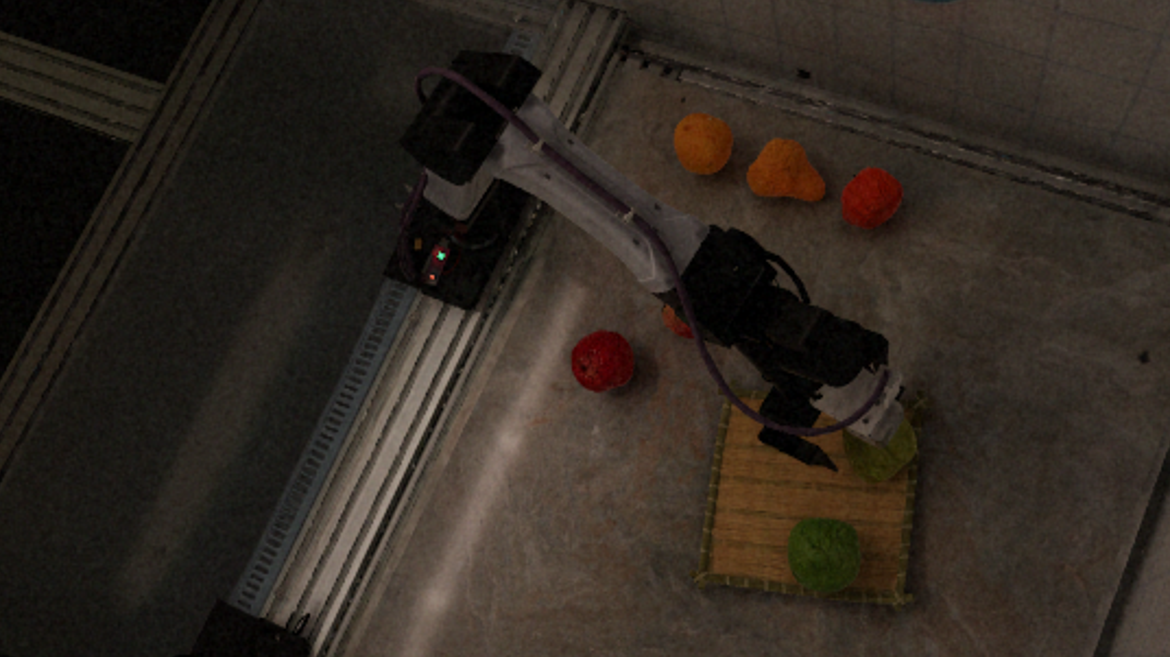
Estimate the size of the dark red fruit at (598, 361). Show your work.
Actual size ≈ 6.9 cm
Edges: (572, 371), (632, 349)
Apparent size = √((632 - 572)² + (371 - 349)²) = 64 px
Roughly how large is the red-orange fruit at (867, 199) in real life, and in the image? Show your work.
Actual size ≈ 6.6 cm
Edges: (847, 221), (892, 175)
Apparent size = √((892 - 847)² + (221 - 175)²) = 64 px
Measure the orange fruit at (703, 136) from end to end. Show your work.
Actual size ≈ 6.5 cm
Edges: (703, 113), (703, 174)
Apparent size = 174 - 113 = 61 px
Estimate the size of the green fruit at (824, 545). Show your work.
Actual size ≈ 7.1 cm
Edges: (824, 517), (824, 591)
Apparent size = 591 - 517 = 74 px
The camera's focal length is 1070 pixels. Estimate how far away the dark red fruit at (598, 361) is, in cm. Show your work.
Distance from the camera = focal length · actual size / apparent size = 1070 · 6.9 / 64 = 115.4 cm
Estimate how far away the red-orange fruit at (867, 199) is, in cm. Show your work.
Distance from the camera = focal length · actual size / apparent size = 1070 · 6.6 / 64 = 110.3 cm
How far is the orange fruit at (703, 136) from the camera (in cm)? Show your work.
Distance from the camera = focal length · actual size / apparent size = 1070 · 6.5 / 61 = 114.0 cm
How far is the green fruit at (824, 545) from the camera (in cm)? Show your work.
Distance from the camera = focal length · actual size / apparent size = 1070 · 7.1 / 74 = 102.7 cm
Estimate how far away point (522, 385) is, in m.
1.208
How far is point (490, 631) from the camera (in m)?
1.145
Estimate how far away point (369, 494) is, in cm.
121.6
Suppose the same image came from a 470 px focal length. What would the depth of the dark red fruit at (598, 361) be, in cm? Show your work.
Distance from the camera = focal length · actual size / apparent size = 470 · 6.9 / 64 = 50.7 cm
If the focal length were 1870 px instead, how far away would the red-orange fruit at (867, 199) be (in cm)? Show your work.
Distance from the camera = focal length · actual size / apparent size = 1870 · 6.6 / 64 = 192.8 cm
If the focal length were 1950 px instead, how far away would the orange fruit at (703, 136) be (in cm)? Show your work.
Distance from the camera = focal length · actual size / apparent size = 1950 · 6.5 / 61 = 207.8 cm
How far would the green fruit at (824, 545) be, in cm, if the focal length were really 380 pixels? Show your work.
Distance from the camera = focal length · actual size / apparent size = 380 · 7.1 / 74 = 36.5 cm
